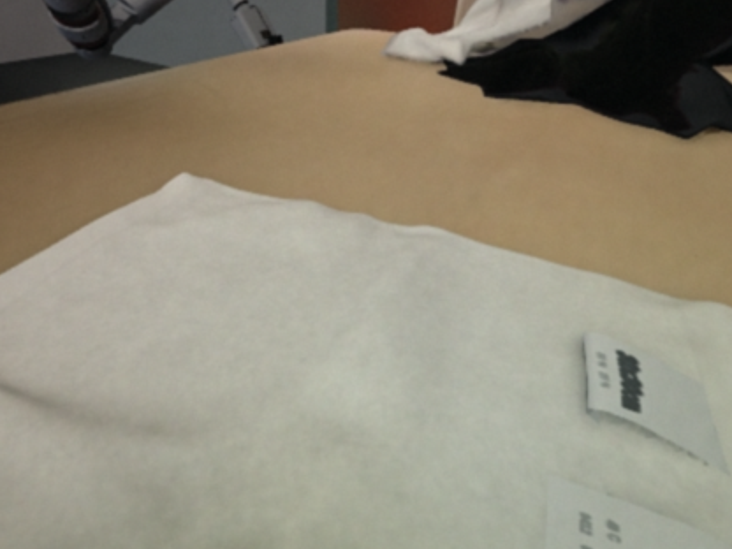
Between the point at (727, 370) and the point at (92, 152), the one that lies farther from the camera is the point at (92, 152).
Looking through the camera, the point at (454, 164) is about 0.281m away.
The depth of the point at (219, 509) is 0.102m.
